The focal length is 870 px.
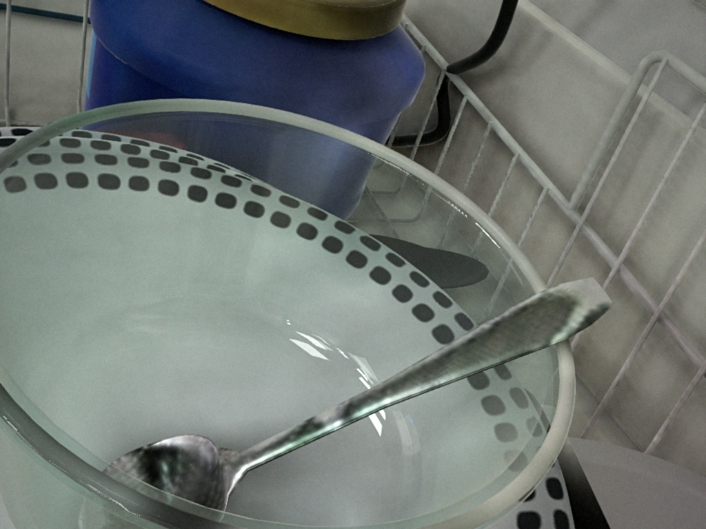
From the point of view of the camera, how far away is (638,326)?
45.1 centimetres

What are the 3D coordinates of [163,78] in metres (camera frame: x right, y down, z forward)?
(-0.093, -0.091, 0.426)

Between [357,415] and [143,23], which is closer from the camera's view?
[357,415]

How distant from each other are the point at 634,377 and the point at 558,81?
17.0cm

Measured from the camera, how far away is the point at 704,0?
0.418 meters

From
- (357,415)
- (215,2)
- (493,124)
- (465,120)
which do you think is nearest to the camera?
(357,415)

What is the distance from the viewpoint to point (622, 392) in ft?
1.522

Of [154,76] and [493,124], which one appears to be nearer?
[154,76]

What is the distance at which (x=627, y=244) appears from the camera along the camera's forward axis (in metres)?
0.403

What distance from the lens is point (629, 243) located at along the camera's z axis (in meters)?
0.403

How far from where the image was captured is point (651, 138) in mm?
437

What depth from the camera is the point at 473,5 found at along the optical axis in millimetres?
560

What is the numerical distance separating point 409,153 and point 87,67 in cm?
24.8

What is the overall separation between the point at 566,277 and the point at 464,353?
28.0cm

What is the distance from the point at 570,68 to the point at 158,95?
22.4cm

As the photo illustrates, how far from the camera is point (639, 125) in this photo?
0.443m

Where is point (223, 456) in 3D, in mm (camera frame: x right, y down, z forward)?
(-35, 52, 238)
